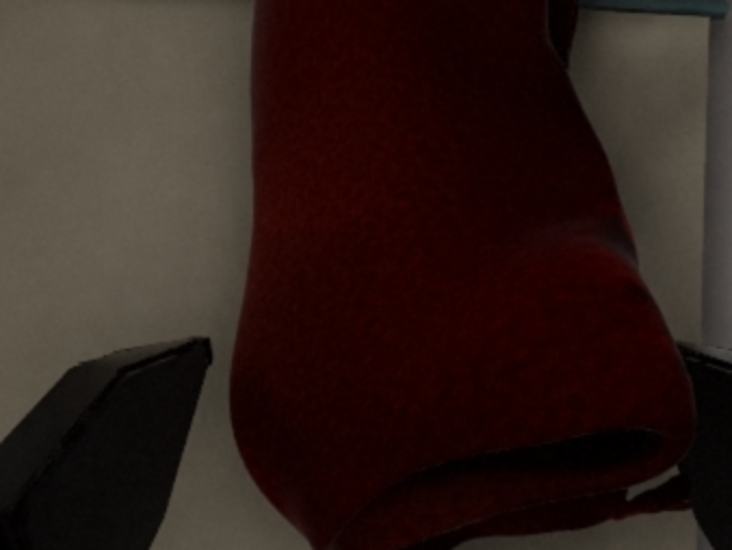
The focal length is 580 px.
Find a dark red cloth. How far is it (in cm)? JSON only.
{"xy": [531, 367], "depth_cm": 7.5}
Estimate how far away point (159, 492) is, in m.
0.09
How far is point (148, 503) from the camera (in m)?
0.08
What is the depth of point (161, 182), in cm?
13.6
